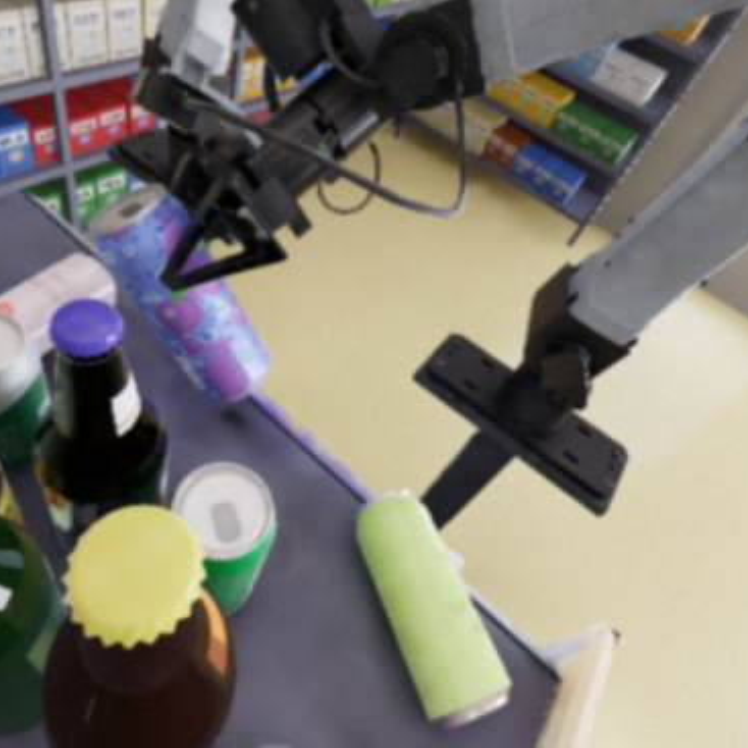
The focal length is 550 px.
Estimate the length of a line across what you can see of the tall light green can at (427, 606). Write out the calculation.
Real size ≈ 5.6 cm
Edge pixels: (391, 624), (465, 589)
Size in pixels = √((465 - 391)² + (624 - 589)²) = 82 px
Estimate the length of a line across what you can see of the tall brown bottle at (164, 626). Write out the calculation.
Real size ≈ 5.9 cm
Edge pixels: (61, 626), (230, 626)
Size in pixels = 230 - 61 = 169 px
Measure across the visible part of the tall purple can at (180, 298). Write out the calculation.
Real size ≈ 17.2 cm
Edge pixels: (120, 195), (240, 398)
Size in pixels = √((240 - 120)² + (398 - 195)²) = 236 px
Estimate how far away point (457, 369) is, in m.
0.55
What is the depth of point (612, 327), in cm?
40.5
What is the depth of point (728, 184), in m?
0.33
